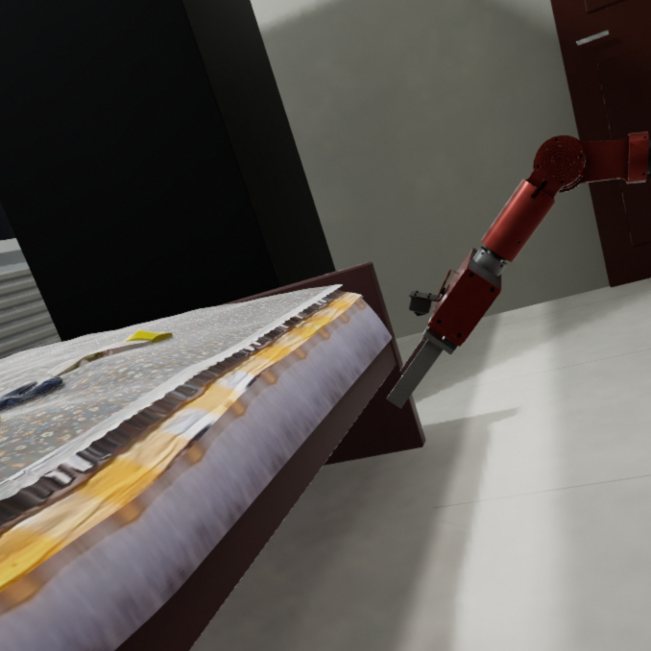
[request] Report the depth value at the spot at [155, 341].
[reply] about 1.242 m
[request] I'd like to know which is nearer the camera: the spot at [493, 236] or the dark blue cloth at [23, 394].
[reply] the spot at [493, 236]
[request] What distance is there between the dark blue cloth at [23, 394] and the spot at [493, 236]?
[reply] about 0.760 m
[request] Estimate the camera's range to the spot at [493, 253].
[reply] about 0.713 m
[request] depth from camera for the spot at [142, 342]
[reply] about 1.211 m
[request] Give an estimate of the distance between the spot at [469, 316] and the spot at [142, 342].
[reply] about 0.728 m
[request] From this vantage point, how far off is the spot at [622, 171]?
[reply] about 0.690 m
